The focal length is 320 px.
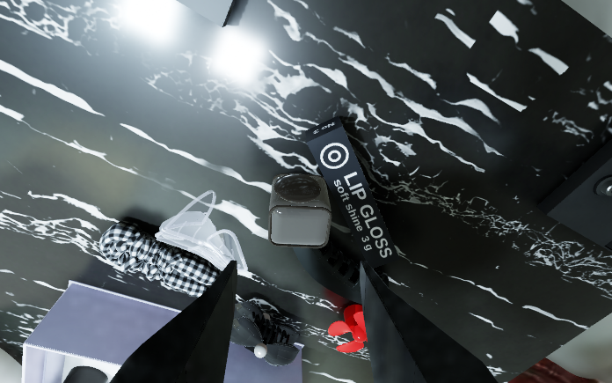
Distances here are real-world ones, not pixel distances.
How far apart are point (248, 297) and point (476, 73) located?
0.25 meters

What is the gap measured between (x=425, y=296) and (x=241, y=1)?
0.912 feet

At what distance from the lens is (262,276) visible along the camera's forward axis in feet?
0.91

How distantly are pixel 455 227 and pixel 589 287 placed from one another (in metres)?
0.15

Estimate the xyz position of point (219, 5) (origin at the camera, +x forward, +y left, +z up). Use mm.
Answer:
(160, 45, 96)

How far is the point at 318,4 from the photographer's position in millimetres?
174

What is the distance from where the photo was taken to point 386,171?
9.02 inches

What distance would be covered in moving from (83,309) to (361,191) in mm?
248

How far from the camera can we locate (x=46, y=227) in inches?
9.59

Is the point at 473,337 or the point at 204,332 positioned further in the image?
the point at 473,337

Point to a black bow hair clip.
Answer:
(252,335)

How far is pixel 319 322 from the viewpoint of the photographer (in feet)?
1.02

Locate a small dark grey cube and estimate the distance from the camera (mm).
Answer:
(298,201), 193 mm

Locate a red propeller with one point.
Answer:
(353, 310)

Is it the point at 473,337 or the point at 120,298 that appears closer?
the point at 120,298

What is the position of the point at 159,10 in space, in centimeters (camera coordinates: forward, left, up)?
(17.2, 8.2, 10.1)

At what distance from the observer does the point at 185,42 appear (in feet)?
0.59

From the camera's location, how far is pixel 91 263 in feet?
0.87

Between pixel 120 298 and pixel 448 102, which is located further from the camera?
pixel 120 298

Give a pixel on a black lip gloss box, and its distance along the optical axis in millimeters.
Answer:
(340, 151), 198 millimeters

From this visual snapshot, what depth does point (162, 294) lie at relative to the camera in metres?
0.29
